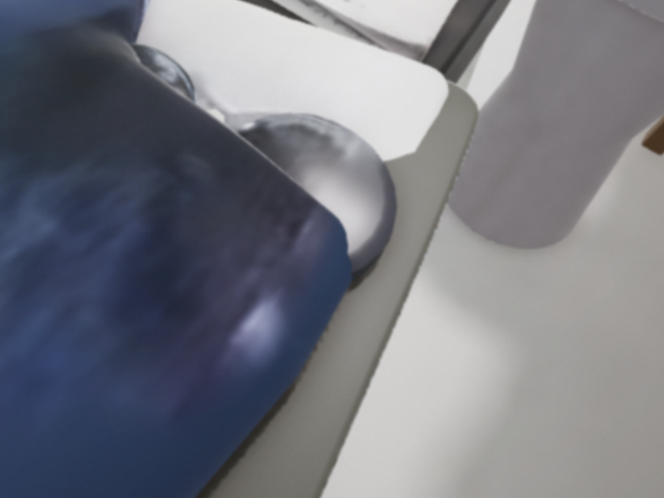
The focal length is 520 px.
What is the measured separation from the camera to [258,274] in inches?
7.54

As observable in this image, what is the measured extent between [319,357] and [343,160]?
93 mm

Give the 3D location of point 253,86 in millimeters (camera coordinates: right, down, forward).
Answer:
(-42, -88, 283)

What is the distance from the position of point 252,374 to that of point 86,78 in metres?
0.147

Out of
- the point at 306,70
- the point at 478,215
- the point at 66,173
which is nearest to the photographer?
the point at 66,173

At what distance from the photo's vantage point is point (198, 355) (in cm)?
16.6

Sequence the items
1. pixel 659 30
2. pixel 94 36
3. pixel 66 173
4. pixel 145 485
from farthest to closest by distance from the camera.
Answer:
1. pixel 659 30
2. pixel 94 36
3. pixel 66 173
4. pixel 145 485

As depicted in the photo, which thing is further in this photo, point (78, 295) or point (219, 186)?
point (219, 186)

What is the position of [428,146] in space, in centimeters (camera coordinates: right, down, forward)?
(5.2, -5.5, 28.3)

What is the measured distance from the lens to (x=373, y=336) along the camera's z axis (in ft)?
0.743

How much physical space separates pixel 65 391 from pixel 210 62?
20.1cm

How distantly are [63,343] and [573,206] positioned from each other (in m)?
0.719

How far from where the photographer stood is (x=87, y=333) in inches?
6.09

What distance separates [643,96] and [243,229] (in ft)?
1.711

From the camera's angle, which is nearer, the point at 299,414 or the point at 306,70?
the point at 299,414

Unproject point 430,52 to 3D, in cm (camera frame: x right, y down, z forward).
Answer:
(6.2, -12.5, 33.5)

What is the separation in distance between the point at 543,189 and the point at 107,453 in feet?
2.190

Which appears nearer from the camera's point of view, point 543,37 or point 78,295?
point 78,295

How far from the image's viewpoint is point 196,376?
0.164m

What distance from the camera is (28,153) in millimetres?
182

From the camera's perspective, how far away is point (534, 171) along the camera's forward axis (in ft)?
2.255

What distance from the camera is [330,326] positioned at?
8.89 inches

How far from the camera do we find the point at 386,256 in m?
0.246
